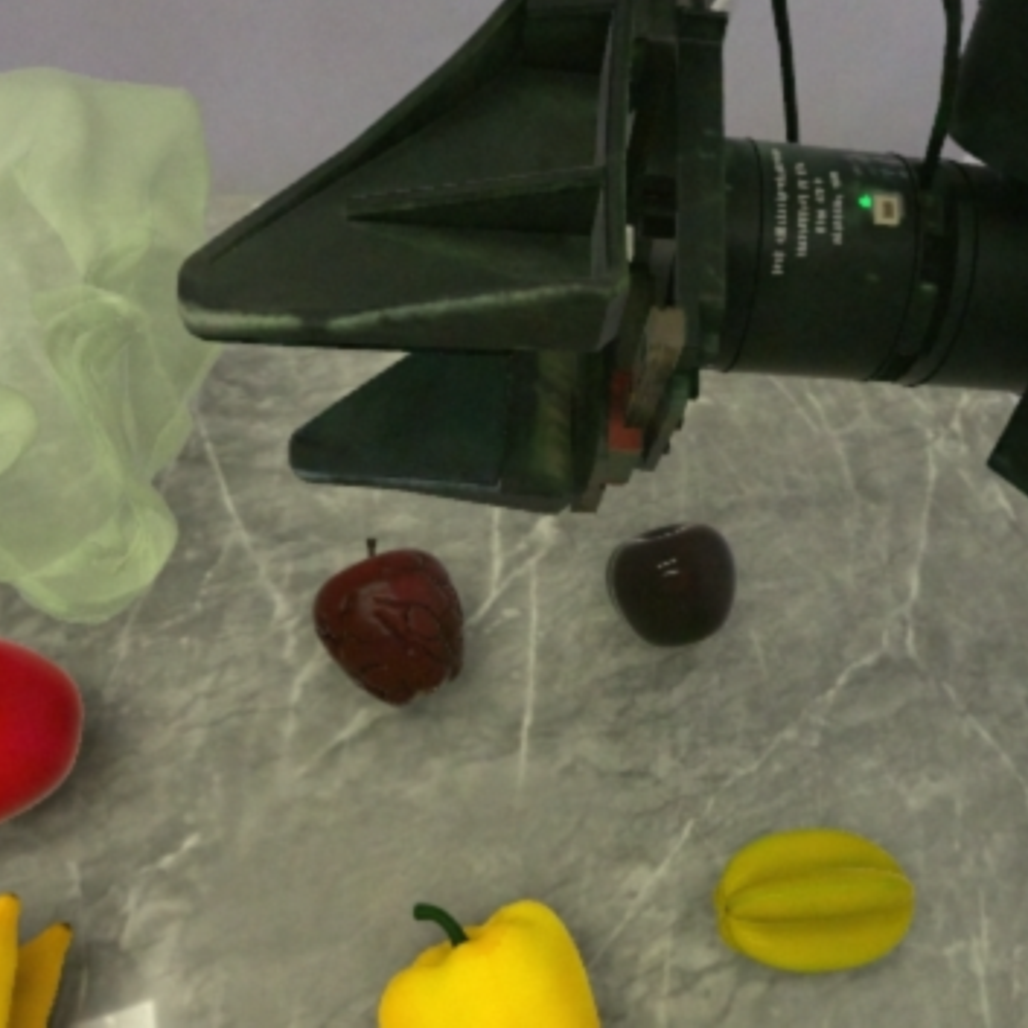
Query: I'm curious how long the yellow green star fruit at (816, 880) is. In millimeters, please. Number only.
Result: 93
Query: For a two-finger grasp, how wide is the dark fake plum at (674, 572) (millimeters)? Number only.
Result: 63
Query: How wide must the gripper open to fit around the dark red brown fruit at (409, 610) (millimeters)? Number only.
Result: 71
